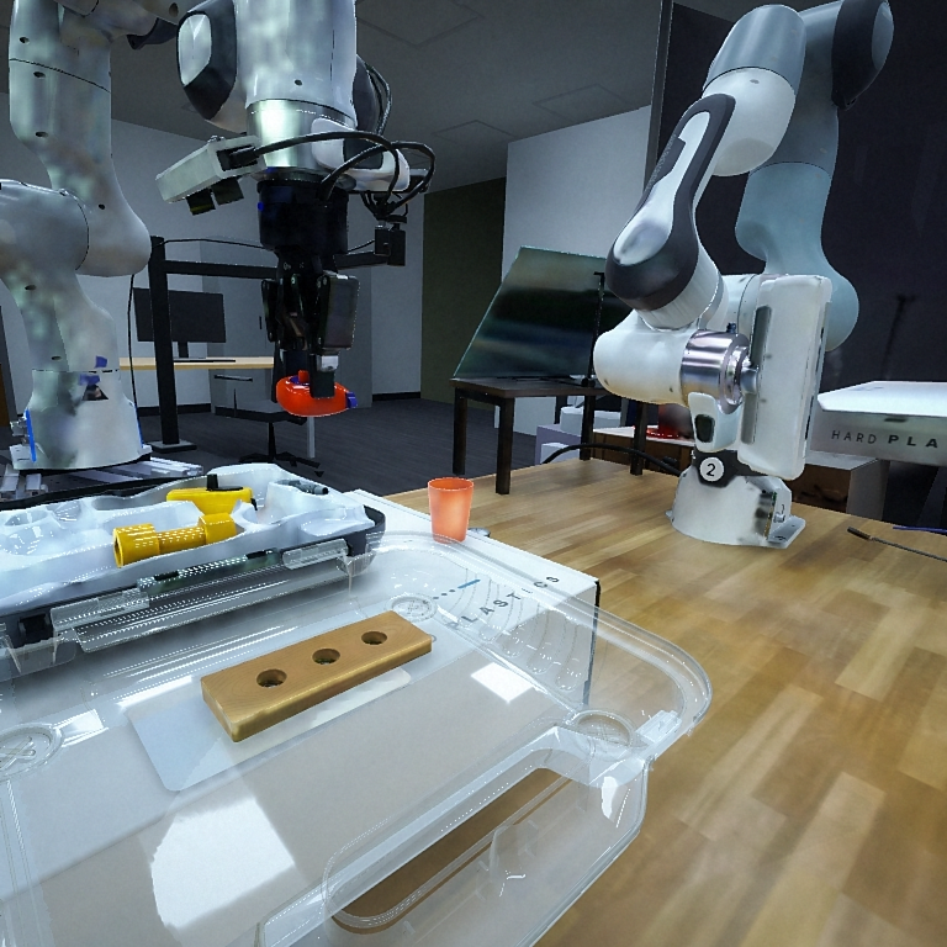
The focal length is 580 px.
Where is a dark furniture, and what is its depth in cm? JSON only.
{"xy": [490, 390], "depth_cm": 104.7}
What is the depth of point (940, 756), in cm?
43.3
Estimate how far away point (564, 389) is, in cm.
108.1
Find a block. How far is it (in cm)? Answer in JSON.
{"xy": [295, 667], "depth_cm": 29.2}
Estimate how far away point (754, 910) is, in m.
0.310
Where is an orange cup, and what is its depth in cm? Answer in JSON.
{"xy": [454, 520], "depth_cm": 50.1}
